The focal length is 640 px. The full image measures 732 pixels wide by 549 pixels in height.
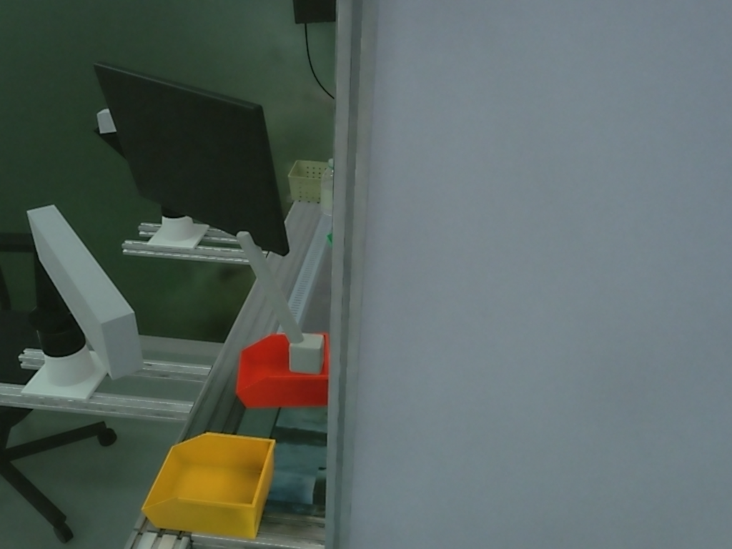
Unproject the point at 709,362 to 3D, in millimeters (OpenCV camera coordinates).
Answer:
(357, 91, 664)

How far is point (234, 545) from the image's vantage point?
0.970 meters

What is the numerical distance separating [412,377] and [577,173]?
28.2 cm

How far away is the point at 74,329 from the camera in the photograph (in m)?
1.193

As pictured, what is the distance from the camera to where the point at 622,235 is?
60.3cm

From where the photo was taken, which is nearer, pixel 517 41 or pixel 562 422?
pixel 517 41

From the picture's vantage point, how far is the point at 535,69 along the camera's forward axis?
53.5 cm

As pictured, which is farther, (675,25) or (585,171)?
(585,171)

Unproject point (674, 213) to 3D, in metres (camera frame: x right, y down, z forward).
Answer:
(0.283, -0.056, 0.587)

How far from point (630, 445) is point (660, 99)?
39.8 cm

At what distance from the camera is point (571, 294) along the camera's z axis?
640 mm

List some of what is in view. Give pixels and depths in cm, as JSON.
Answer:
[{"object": "yellow parts bin", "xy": [233, 501], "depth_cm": 100.8}, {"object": "perforated beige basket", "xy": [307, 193], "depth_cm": 206.6}]

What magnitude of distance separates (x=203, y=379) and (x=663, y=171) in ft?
3.252

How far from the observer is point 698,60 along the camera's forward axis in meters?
0.519

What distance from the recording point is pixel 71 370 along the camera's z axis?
1.215 metres

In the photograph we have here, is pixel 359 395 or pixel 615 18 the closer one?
pixel 615 18

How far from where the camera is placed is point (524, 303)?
65.0 cm

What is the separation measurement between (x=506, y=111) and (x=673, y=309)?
267 millimetres
